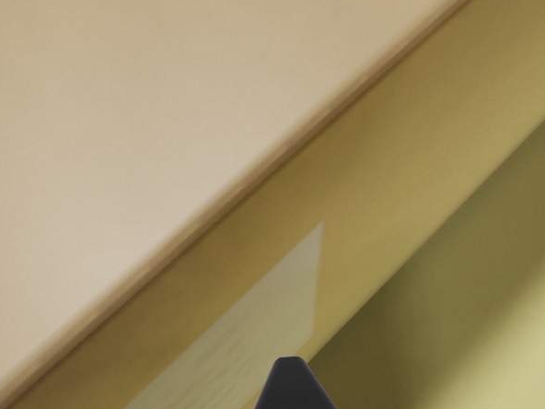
Between the surface at (295,314) and the surface at (429,47), the one more in the foreground is the surface at (429,47).
Along the camera's viewing axis, the surface at (298,72) is 93 millimetres out.
Along the camera's viewing axis, the surface at (195,20) is 98 millimetres out.
As far as I can tell, the surface at (442,167) is 171 millimetres from the camera.
